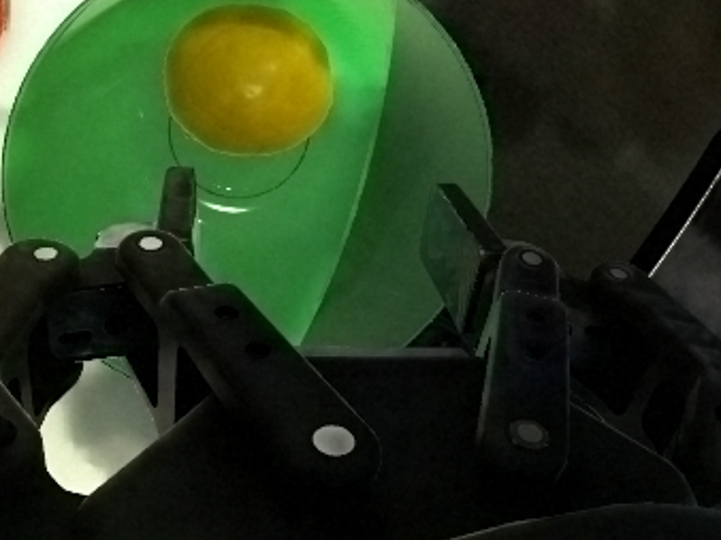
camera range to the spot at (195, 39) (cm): 20.7
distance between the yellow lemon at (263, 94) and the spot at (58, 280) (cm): 12.3
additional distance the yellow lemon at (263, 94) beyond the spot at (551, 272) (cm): 7.8
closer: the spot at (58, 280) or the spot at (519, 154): spot at (58, 280)
